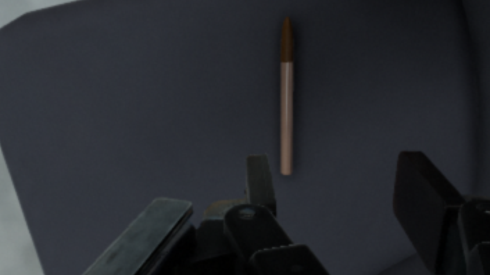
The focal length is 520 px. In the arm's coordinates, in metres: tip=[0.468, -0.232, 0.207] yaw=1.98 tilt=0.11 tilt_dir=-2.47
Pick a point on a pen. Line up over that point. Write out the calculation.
Pen: at (288, 135)
Going straight down, the gripper lands at: (279, 72)
Error right in the image: about 0.006 m
Error up in the image: about -0.049 m
Image right, in the arm's axes = (cos(yaw), sin(yaw)) = (cos(1.98), sin(1.98)) = (-0.398, 0.917)
Image up, in the arm's axes = (-sin(yaw), cos(yaw)) = (-0.917, -0.398)
Move = error right * image right + error up * image up = 0.006 * (-0.398, 0.917) + (-0.049) * (-0.917, -0.398) = (0.043, 0.025) m
Target = tip + move = (0.468, -0.232) + (0.043, 0.025) = (0.511, -0.207) m
Distance to move = sqrt(0.043^2 + 0.025^2) = 0.050 m
Lined up already (within 0.02 m)? 0.050 >= 0.02, so no
